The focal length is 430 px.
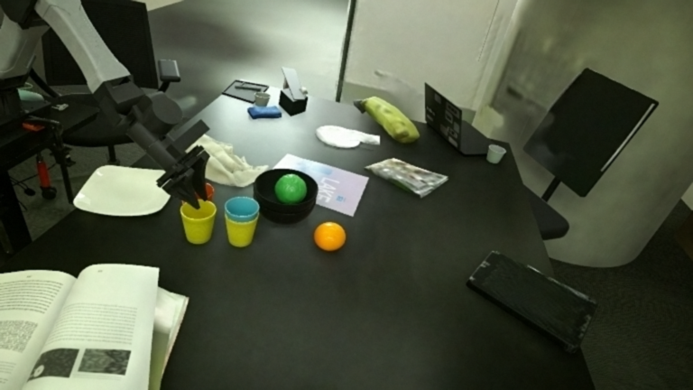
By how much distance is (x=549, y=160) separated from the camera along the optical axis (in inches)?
81.01

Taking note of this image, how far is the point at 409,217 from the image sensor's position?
1.256 meters

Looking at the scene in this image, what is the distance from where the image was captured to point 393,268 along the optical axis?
41.72 inches

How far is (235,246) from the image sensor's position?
102.2 centimetres

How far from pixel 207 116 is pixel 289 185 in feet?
2.136

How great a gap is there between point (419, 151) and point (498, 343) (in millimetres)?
863

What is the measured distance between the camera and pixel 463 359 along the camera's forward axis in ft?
2.856

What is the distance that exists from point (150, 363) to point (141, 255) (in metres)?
0.309

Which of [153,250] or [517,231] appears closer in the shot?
[153,250]

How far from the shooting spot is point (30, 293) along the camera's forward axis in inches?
29.55

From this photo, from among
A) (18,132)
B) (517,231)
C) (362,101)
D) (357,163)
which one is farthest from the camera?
(362,101)

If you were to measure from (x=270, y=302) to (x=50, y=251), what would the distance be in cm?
48.3

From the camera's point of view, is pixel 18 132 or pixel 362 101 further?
pixel 362 101

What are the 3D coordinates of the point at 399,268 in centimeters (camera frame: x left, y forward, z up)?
(-13.1, 106.3, -18.3)

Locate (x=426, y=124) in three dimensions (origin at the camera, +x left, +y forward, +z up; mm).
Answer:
(-349, 1867, 309)

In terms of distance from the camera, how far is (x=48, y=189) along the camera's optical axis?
209.4 centimetres

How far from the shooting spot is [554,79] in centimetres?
211.5
